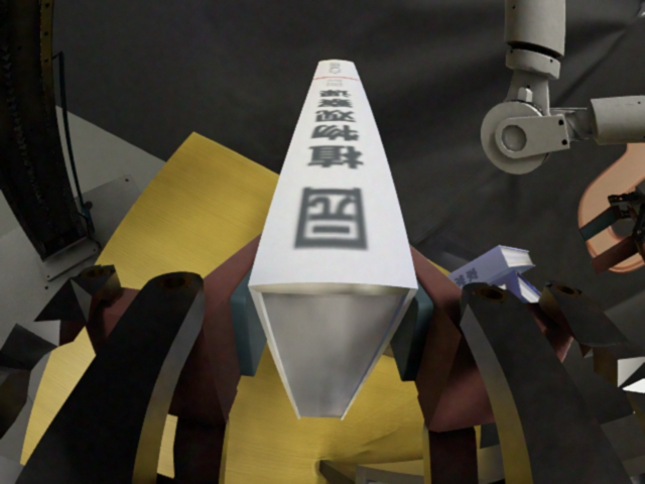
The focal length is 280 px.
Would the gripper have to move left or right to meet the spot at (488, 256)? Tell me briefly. Right, that's it.
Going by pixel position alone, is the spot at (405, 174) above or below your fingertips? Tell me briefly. In the image, the spot at (405, 174) is above the fingertips.
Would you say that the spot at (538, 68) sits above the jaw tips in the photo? Yes.
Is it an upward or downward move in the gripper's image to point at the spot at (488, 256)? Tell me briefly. Should be down.
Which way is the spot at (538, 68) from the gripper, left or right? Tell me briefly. Right, judging by the image.
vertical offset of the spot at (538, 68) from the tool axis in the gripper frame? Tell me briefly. Move the gripper 144 mm up.
